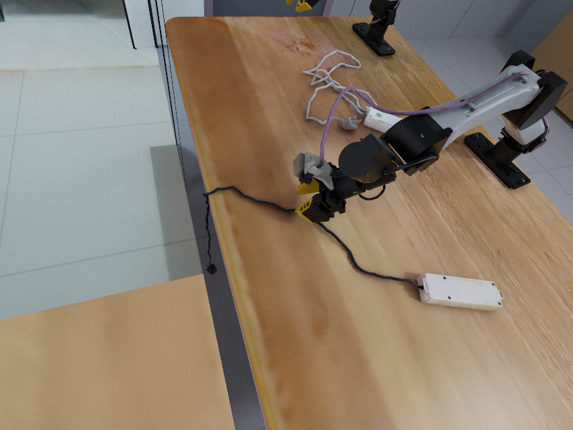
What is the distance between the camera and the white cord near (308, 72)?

37.8 inches

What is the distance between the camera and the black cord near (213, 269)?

40.9 inches

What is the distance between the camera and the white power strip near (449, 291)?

24.4 inches

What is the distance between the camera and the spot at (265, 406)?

18.6 inches

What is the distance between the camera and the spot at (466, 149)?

36.3 inches

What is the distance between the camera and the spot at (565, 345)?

25.5 inches

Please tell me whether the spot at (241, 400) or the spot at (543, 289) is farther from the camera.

The spot at (241, 400)

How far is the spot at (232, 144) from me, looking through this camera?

29.4 inches

